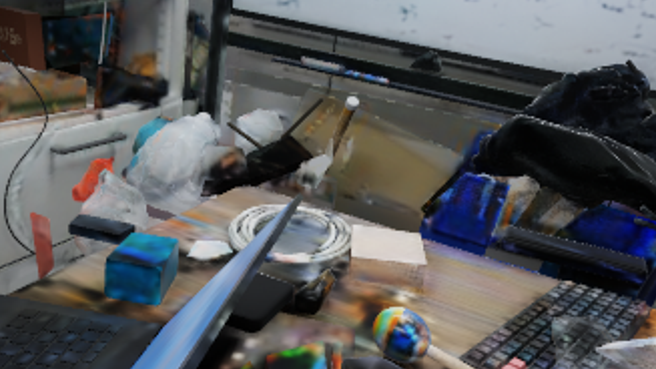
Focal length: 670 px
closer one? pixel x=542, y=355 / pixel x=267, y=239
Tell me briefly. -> Pixel x=267, y=239 is nearer.
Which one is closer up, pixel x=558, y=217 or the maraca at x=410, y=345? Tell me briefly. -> The maraca at x=410, y=345 is nearer the lens.
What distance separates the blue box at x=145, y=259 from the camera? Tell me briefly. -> It's about 727 mm away.
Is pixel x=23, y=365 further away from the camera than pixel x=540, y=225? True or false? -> False.
